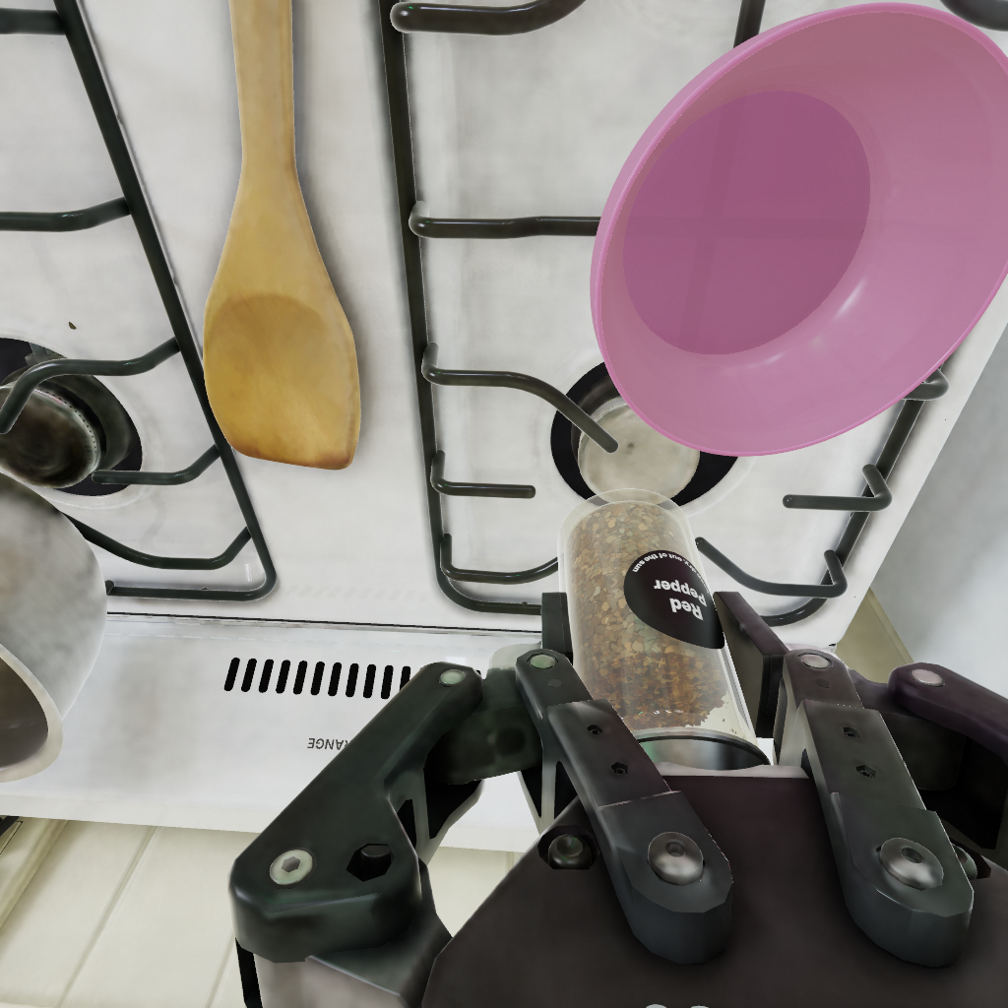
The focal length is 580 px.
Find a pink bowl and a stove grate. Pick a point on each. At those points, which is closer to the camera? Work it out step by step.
Pink bowl: pixel (826, 147), depth: about 18.5 cm
Stove grate: pixel (426, 372), depth: about 24.4 cm
Comparison: 18.5 < 24.4
Closer to the camera: pink bowl
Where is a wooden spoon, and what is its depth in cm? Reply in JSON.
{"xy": [291, 415], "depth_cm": 27.0}
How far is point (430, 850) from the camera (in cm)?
10.5
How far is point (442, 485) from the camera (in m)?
0.277
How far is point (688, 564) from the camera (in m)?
0.159
